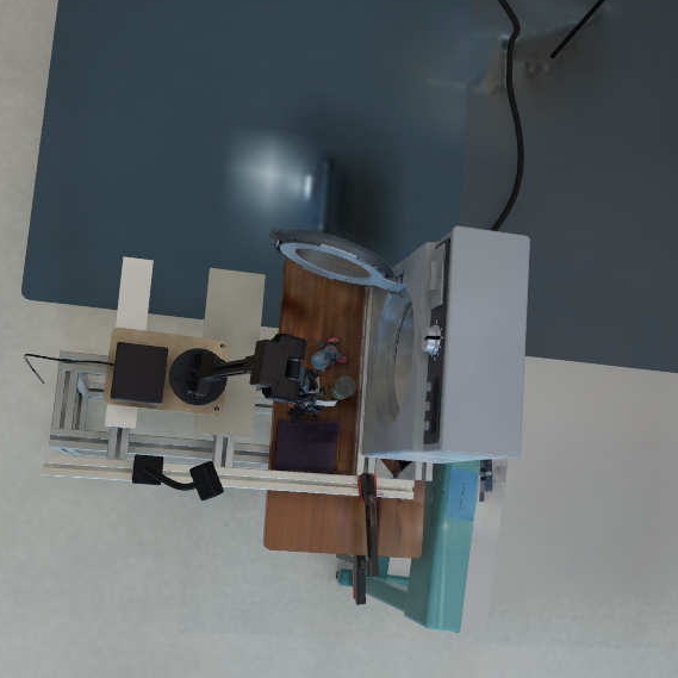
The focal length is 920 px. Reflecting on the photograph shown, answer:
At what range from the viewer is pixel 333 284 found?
1915mm

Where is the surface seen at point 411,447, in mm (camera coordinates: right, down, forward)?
(120, 180, 1519)

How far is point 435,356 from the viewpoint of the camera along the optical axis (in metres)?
1.498

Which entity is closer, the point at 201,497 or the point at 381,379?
the point at 201,497

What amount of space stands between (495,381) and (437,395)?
0.093 meters

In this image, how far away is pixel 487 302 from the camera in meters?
1.476

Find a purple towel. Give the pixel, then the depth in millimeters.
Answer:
(304, 440), 1847 millimeters

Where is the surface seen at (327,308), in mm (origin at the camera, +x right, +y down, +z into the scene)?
(-25, -64, 1904)

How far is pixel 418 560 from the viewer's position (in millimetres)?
1919

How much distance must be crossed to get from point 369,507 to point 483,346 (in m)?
0.488

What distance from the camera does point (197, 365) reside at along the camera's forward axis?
1610mm

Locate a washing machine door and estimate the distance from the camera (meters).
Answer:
(328,255), 1.662 meters

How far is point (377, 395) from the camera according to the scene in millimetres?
1797

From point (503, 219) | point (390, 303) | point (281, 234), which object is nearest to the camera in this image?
point (281, 234)

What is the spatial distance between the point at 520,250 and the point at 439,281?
141mm

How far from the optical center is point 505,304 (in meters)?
1.483

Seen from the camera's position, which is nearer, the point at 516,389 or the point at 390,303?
the point at 516,389

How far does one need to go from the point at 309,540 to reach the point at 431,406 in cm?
49.4

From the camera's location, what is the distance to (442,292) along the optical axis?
1492 mm
